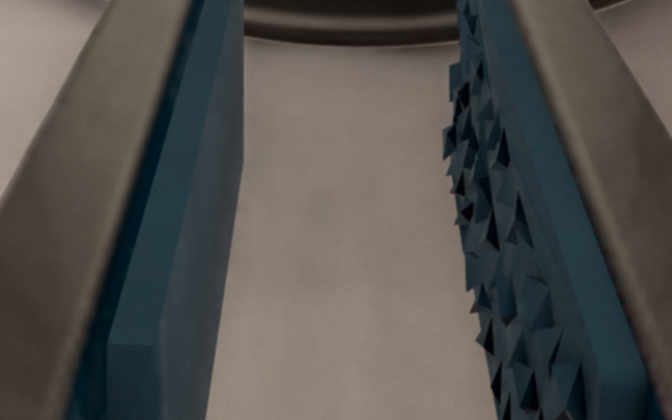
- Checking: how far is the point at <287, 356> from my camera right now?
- around 14.2 centimeters
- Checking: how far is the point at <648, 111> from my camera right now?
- around 6.8 centimeters
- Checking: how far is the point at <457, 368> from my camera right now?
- around 14.2 centimeters
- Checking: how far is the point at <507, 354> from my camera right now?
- around 6.7 centimeters
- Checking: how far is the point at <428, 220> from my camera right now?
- around 15.1 centimeters
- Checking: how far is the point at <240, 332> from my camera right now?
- around 14.3 centimeters
